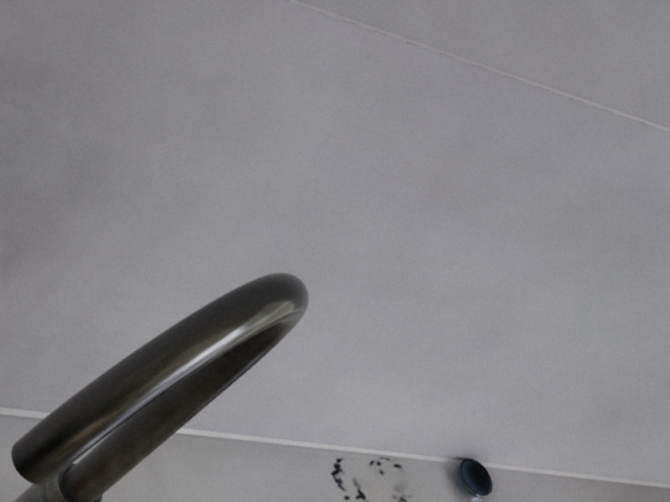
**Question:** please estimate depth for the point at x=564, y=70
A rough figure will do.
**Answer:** The distance from the camera to the point at x=564, y=70 is 0.91 m.

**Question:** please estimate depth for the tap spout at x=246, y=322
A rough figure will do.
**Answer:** The distance from the camera to the tap spout at x=246, y=322 is 0.72 m.

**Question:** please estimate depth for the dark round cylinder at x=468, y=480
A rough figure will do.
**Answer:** The distance from the camera to the dark round cylinder at x=468, y=480 is 1.34 m.

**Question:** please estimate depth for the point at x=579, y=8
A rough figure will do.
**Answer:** The distance from the camera to the point at x=579, y=8 is 0.87 m.

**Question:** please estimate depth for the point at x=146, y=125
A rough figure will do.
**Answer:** The distance from the camera to the point at x=146, y=125 is 0.85 m.

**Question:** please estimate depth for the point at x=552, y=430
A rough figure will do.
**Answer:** The distance from the camera to the point at x=552, y=430 is 1.35 m.

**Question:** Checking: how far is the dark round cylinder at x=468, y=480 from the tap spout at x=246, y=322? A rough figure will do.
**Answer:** The distance separating the dark round cylinder at x=468, y=480 and the tap spout at x=246, y=322 is roughly 0.65 m.

